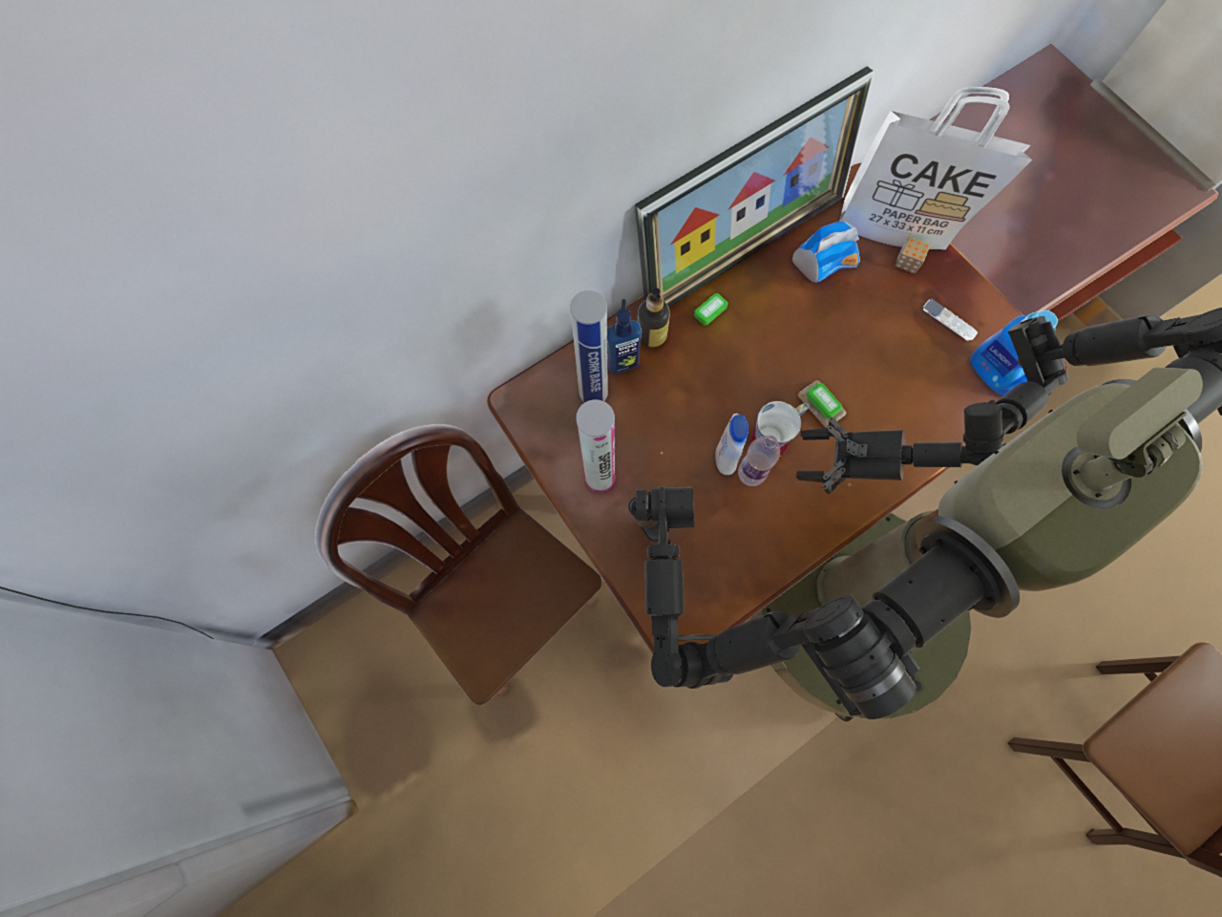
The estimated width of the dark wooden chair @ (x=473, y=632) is 0.4 m.
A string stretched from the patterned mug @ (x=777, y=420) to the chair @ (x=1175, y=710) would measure 1.3 m.
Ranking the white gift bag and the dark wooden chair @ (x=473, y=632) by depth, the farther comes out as the dark wooden chair.
